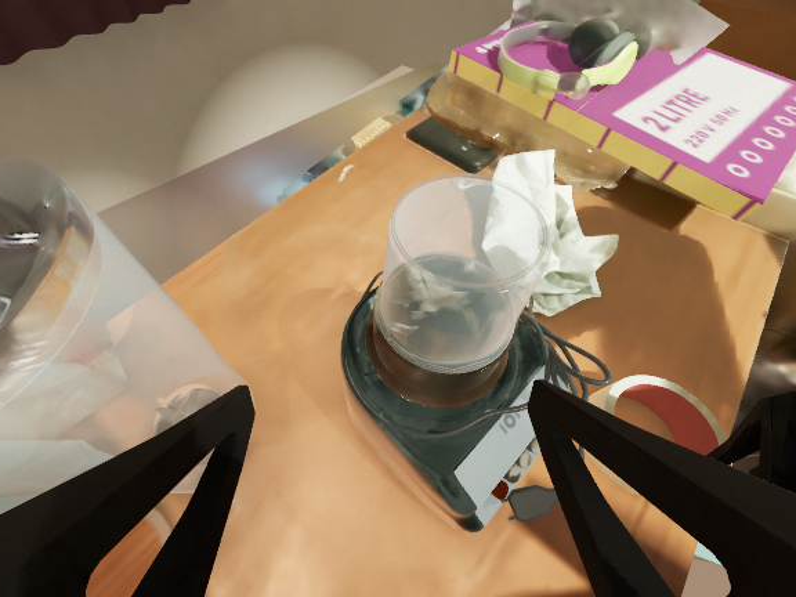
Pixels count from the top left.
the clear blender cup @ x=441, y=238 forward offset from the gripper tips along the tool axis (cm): 5.0
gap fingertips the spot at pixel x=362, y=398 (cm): 12.2
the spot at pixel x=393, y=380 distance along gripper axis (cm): 8.1
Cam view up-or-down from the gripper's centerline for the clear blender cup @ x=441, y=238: up
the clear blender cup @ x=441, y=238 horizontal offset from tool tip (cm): 2.3 to the right
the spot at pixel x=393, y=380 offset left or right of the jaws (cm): 0.6 to the right
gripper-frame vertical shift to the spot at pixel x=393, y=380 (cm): 6.4 down
